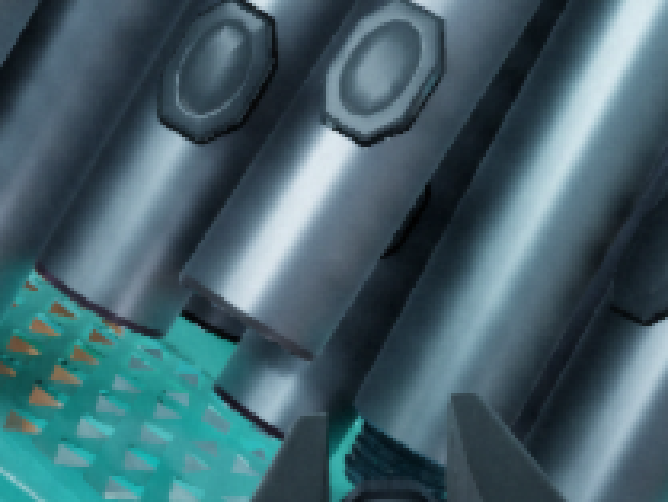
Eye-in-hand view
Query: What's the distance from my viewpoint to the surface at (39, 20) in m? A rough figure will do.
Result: Roughly 0.17 m.
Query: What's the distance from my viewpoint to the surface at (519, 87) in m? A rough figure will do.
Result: Roughly 0.19 m.
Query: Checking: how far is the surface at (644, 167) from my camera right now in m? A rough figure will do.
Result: Roughly 0.18 m.
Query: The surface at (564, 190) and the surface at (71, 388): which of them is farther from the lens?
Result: The surface at (71, 388).
